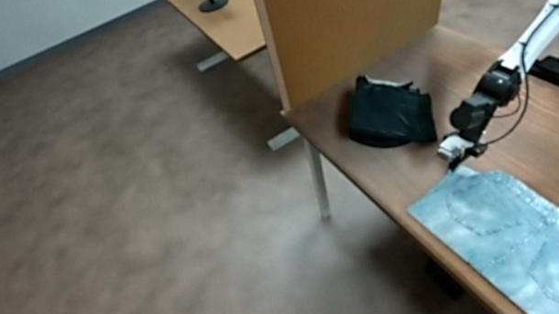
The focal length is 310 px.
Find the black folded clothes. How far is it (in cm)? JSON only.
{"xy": [384, 127], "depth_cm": 100.2}
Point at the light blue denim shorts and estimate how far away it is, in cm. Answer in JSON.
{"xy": [466, 210], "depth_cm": 82.9}
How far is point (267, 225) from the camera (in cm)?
183.8
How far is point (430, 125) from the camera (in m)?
1.03
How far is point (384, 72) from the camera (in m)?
1.26
